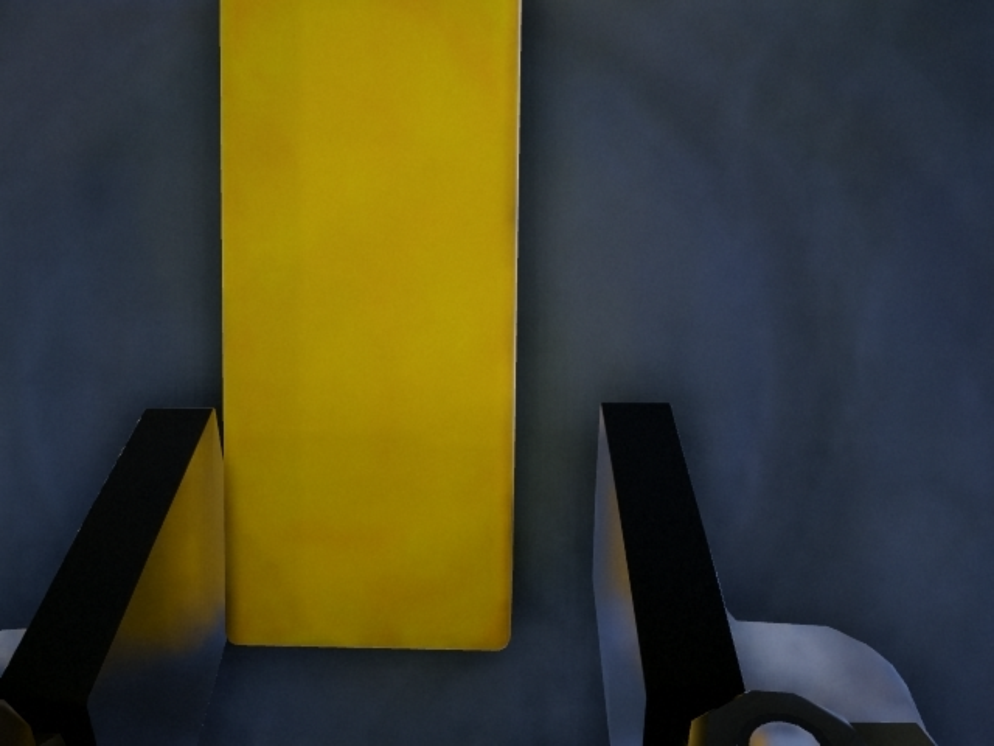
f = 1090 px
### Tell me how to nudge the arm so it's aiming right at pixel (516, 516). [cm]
Right 1.1cm / down 1.0cm.

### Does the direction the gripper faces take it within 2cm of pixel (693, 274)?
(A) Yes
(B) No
(B) No

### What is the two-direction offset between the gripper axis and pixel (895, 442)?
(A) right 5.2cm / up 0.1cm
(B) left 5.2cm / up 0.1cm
(A) right 5.2cm / up 0.1cm

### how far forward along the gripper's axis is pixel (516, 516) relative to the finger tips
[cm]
0.9cm.

